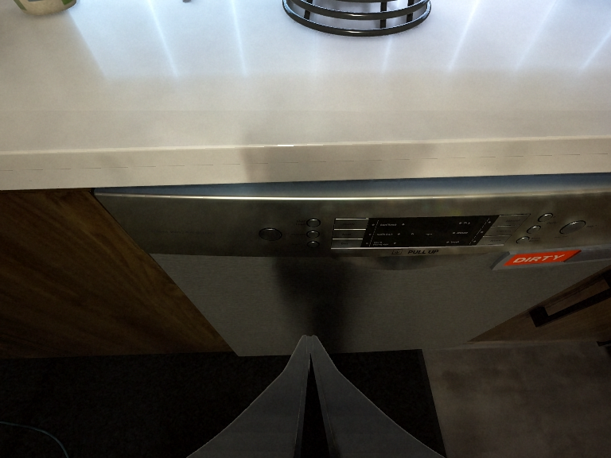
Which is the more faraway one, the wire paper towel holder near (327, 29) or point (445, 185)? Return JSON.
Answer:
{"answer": "wire paper towel holder near (327, 29)"}
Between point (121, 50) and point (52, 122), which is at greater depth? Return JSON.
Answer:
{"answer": "point (121, 50)"}
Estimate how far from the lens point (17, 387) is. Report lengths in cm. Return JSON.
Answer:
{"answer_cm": 88.1}
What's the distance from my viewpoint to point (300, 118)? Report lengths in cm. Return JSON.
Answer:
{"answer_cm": 22.4}
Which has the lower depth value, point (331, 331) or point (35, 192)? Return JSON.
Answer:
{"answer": "point (35, 192)"}
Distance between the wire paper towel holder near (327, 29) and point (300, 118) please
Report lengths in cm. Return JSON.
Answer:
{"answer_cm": 14.1}
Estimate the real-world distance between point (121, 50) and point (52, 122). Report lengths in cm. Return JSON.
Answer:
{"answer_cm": 11.2}
